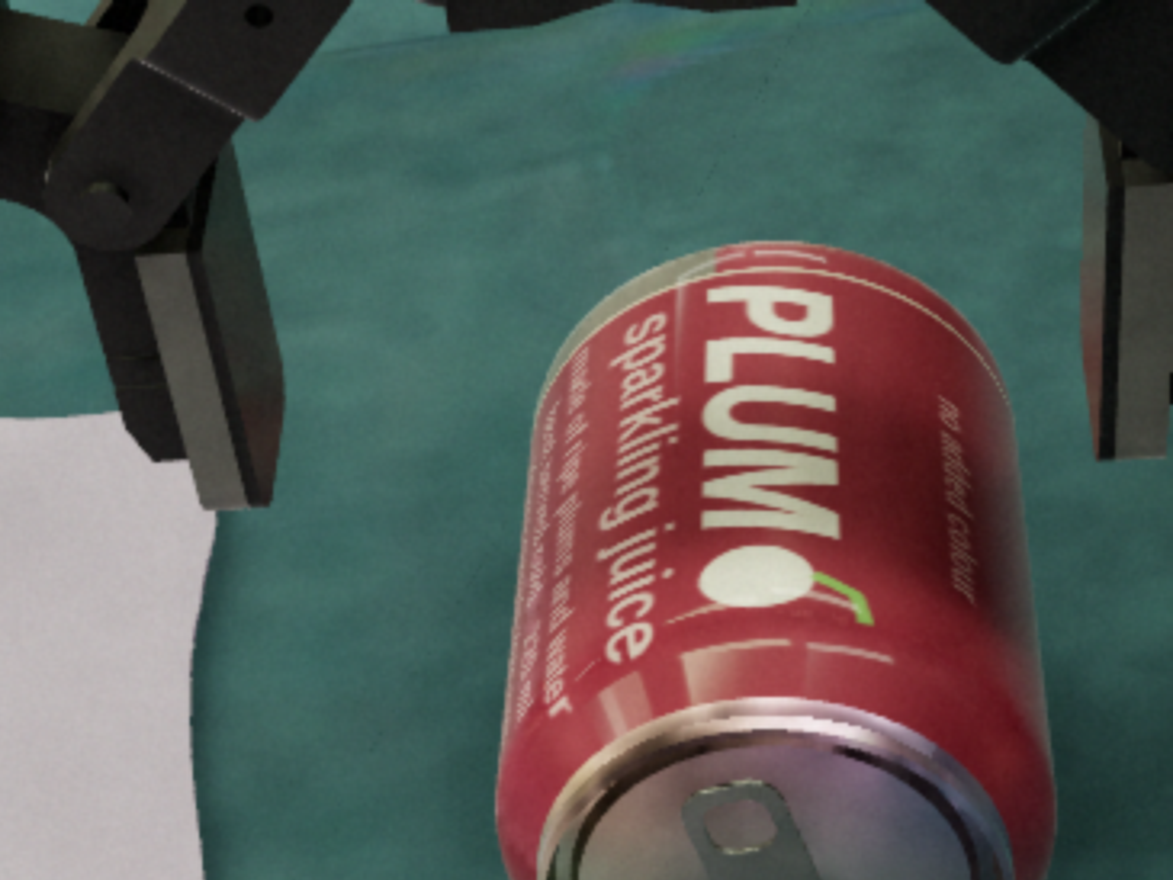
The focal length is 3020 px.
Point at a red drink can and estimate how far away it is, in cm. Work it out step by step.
Pixel: (859, 878)
Edges: (510, 656), (1041, 656)
Span in the image = 1041 − 510 = 531 px
True span ≈ 5.8 cm
Distance from the camera = focal length × true span ÷ span in the image = 3020 × 5.8 ÷ 531 = 33.0 cm
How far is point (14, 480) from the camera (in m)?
0.448
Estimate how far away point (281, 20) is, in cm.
26.3
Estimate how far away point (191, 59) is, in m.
0.267
